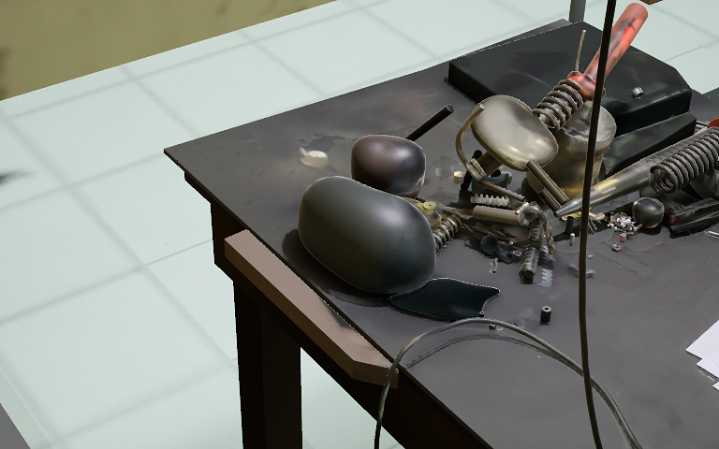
I'd like the distance from the camera to the dark cord at pixel (590, 164). Use inches.
=> ~25.6 inches
Farther one, the surface at (426, 139) or the surface at (662, 390)?
=> The surface at (426, 139)
What's the depth to the dark rounded knob at pixel (643, 210)? Use inches.
=> ~44.1 inches
